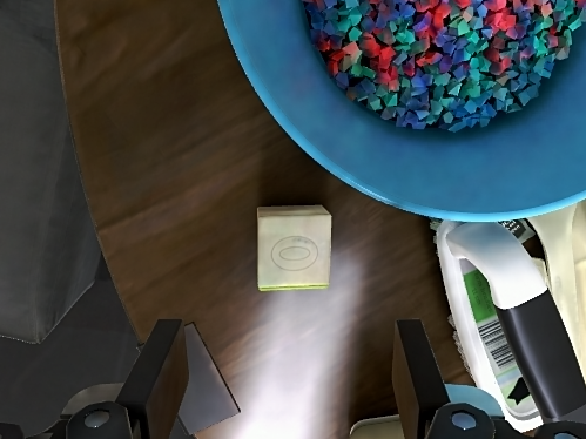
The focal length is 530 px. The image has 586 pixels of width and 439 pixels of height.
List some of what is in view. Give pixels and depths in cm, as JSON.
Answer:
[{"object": "toy block", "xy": [289, 250], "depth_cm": 20.8}, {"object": "colored gravel", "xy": [487, 17], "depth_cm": 20.6}]

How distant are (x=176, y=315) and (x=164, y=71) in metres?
0.106

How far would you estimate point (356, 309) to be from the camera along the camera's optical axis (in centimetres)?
24.5

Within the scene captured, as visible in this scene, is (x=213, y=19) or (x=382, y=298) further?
(x=382, y=298)

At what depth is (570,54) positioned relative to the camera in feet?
0.710

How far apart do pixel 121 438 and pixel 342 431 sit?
6.91 inches

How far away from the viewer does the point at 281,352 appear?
0.245 meters

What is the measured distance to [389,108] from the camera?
21.2 cm

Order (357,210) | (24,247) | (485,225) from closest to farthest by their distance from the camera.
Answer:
(485,225)
(357,210)
(24,247)

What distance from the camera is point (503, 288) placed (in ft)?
0.592

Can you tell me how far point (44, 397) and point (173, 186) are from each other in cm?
129.8

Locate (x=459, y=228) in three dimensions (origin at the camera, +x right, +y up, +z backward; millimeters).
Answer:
(67, -4, -208)

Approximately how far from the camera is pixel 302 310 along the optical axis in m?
0.242

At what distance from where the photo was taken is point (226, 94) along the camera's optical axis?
22.2 centimetres

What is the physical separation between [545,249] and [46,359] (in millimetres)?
1315

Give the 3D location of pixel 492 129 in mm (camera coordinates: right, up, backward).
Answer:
(83, 37, -217)

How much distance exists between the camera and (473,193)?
7.21 inches

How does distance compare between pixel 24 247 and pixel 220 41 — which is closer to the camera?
pixel 220 41
